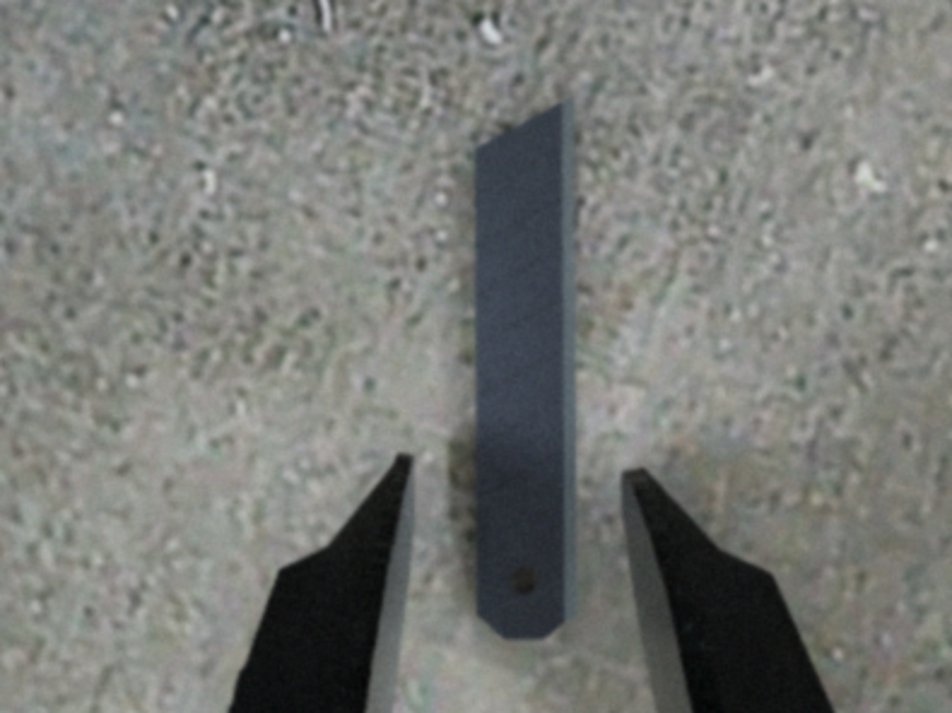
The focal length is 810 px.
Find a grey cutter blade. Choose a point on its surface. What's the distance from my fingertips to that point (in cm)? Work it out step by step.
Where the fingertips would meet: pixel (517, 477), depth ≈ 13.5 cm
Grey cutter blade: pixel (541, 152), depth ≈ 14.8 cm
Forward = object depth − fingertip depth = 14.8 − 13.5 = 1.3 cm
Right of the fingertips ≈ 0.5 cm
Down from the fingertips ≈ -5.6 cm
Straight-line distance = √(forward² + right² + down²) = √(1.3² + 0.5² + (-5.6)²) = 5.8 cm
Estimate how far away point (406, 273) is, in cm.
14.9
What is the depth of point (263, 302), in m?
0.15
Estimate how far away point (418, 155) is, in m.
0.15
